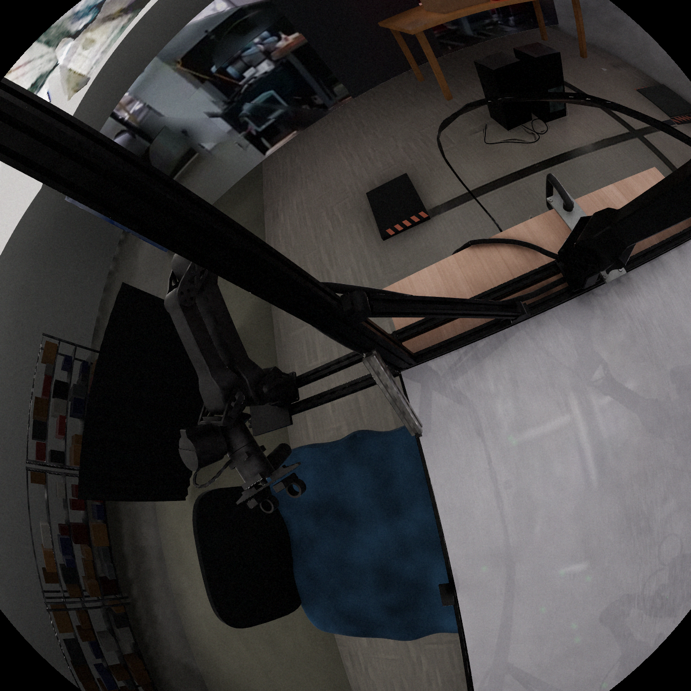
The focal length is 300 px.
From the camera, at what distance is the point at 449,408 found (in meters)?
0.472

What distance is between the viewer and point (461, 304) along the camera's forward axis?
37.2 centimetres

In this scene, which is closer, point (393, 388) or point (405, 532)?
point (393, 388)

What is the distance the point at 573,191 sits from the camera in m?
1.081

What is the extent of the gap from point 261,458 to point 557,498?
48.4cm

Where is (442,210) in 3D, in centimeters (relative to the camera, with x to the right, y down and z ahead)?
(52.8, -73.7, 146.2)

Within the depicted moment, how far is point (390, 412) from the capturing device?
1327 millimetres

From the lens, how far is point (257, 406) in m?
0.671

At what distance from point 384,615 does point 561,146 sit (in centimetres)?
229.4

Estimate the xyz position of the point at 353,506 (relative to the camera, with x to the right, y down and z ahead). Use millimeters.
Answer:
(23, 442, 743)

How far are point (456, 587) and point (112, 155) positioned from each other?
0.657 metres

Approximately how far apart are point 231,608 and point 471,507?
0.733 m

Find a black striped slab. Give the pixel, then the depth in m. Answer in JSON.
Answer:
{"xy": [400, 210], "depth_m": 1.568}

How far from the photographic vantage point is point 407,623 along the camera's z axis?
54.4 cm

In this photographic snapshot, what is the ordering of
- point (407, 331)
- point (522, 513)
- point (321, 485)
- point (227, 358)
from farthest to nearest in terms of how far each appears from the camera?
point (321, 485) → point (407, 331) → point (227, 358) → point (522, 513)

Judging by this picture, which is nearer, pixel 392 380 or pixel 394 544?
pixel 392 380

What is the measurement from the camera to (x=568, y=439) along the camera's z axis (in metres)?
0.356

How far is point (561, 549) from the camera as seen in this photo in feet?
0.994
